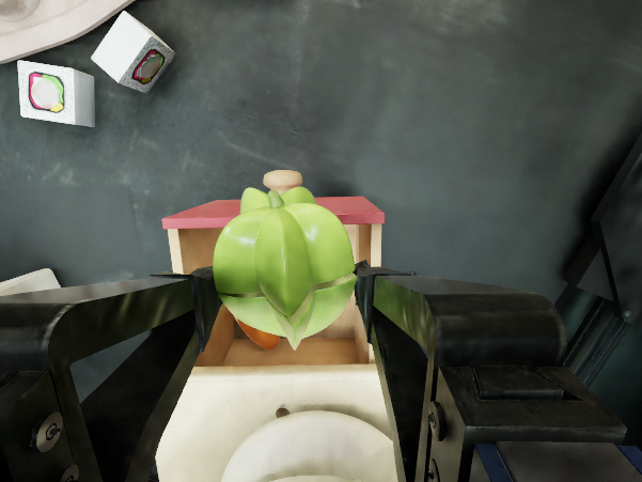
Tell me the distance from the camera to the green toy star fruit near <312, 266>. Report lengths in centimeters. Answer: approximately 11.0 cm
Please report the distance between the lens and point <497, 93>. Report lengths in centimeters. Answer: approximately 24.7 cm
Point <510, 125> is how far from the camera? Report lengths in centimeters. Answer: approximately 25.2 cm
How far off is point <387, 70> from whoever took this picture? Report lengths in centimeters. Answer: approximately 24.3 cm
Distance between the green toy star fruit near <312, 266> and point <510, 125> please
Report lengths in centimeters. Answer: approximately 22.5 cm
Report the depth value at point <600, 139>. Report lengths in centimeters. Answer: approximately 25.4 cm
